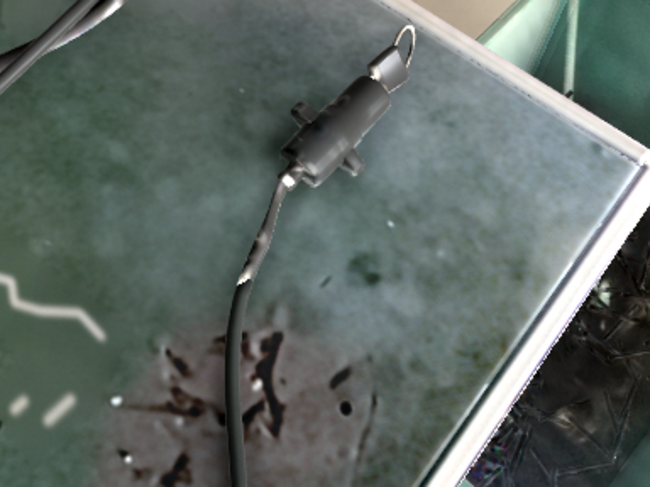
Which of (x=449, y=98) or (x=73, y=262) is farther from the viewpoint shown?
(x=449, y=98)

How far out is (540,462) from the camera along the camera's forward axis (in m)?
1.195

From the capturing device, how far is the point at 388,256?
1.449 ft

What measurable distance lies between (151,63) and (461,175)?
0.516 ft

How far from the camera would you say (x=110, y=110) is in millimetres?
464

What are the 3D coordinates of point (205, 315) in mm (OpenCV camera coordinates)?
(-51, 31, 423)

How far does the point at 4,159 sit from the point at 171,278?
97 millimetres

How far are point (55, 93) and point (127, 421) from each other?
0.537ft

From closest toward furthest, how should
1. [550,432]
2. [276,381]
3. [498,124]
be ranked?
[276,381], [498,124], [550,432]

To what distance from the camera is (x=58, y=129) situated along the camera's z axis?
0.458 m

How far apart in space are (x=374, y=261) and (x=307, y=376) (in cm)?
6.2

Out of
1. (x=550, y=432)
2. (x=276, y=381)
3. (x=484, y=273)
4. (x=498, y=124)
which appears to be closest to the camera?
(x=276, y=381)

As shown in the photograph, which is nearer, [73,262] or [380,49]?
[73,262]

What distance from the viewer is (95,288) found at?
1.392ft

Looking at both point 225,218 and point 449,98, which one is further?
point 449,98

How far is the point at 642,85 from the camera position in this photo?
4.088 feet

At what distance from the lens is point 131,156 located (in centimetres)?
45.4

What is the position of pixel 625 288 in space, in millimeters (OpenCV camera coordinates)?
(393, 59, 1306)

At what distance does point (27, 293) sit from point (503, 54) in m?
0.877

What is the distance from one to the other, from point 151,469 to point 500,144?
219 mm

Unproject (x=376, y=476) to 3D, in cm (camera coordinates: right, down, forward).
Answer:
(2.1, 9.3, 39.8)

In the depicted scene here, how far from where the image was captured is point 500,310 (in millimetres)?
434

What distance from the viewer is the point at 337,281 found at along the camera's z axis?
1.425ft
